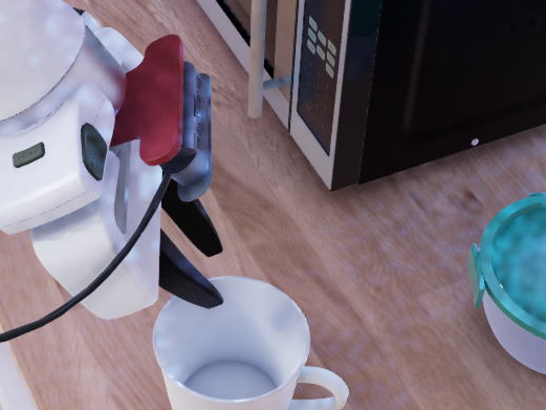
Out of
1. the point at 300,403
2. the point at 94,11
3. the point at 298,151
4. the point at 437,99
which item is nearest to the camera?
the point at 300,403

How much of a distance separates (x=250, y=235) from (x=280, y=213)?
0.04m

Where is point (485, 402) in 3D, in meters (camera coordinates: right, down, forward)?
(0.155, 0.144, 0.871)

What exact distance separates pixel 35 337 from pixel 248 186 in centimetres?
22.9

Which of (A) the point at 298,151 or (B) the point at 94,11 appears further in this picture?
(B) the point at 94,11

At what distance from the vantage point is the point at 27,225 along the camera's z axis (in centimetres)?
65.3

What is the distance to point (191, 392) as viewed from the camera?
0.77 m

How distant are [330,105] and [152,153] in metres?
0.30

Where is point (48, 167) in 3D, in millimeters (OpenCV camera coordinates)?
(-122, -21, 643)

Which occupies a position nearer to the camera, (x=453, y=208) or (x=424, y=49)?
(x=424, y=49)

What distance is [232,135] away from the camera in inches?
41.41

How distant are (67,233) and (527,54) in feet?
1.55

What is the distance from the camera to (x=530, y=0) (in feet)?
3.06

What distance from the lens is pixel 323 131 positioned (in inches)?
37.89

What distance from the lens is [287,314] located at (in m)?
0.82

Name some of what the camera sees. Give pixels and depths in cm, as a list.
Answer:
- white mug [241, 390]: 86.3 cm

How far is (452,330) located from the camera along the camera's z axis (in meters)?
0.91

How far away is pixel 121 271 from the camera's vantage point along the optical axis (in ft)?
2.19
